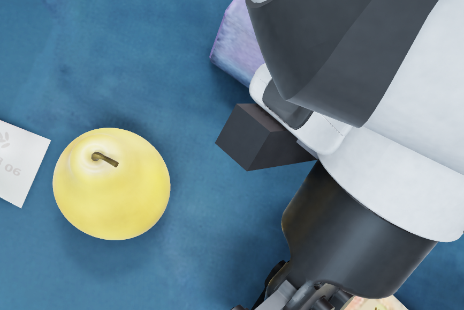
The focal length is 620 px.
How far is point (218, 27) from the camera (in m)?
0.494
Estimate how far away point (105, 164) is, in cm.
35.2
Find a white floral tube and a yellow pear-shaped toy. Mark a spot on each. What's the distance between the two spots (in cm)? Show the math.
White floral tube: at (6, 164), depth ≈ 43.9 cm
Yellow pear-shaped toy: at (94, 193), depth ≈ 36.7 cm
Gap across the image ≈ 7.9 cm
Depth gap = 43.9 - 36.7 = 7.2 cm
Distance = √(gap across the image² + depth gap²) = √(7.9² + 7.2²) = 10.7 cm
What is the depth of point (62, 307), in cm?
43.0
